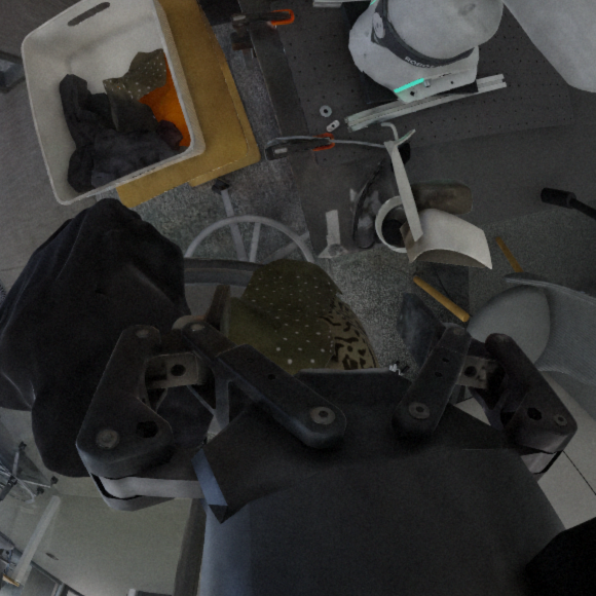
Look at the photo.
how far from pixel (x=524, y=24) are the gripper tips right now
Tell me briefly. The distance separating pixel (x=524, y=24) from the fingertips is 255 mm.
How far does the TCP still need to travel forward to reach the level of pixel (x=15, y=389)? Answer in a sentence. The forward distance from the fingertips along the approach axis to pixel (x=15, y=389) is 48 mm.
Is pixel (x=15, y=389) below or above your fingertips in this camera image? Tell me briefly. Pixel (x=15, y=389) appears below the fingertips in the camera image.
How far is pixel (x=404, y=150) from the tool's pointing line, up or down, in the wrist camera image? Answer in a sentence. To bring the jaws onto pixel (x=404, y=150) vertically in the wrist view, the gripper should travel 72 mm up.
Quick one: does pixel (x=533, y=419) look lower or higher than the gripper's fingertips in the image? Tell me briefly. Pixel (x=533, y=419) is lower in the image.
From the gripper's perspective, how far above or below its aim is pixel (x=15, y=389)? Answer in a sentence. In the wrist view, the vertical jog that puts the tool tip in line with pixel (x=15, y=389) is 144 mm down.
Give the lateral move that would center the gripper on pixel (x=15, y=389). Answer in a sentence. For the fingers to line up with pixel (x=15, y=389), the hand should shift 292 mm to the left.
